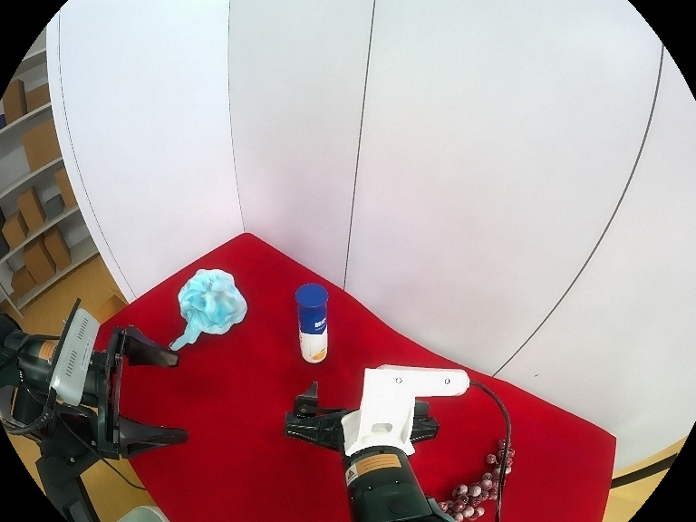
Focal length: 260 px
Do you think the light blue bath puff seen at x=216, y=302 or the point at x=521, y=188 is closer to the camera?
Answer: The point at x=521, y=188
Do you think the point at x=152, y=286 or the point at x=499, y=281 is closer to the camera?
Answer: The point at x=499, y=281
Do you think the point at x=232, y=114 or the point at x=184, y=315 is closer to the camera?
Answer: The point at x=184, y=315
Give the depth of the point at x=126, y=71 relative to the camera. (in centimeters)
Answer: 29.6 cm
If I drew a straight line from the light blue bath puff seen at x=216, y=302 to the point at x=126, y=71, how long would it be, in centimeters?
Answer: 52.6 cm
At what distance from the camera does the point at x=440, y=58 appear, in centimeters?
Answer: 26.4 cm
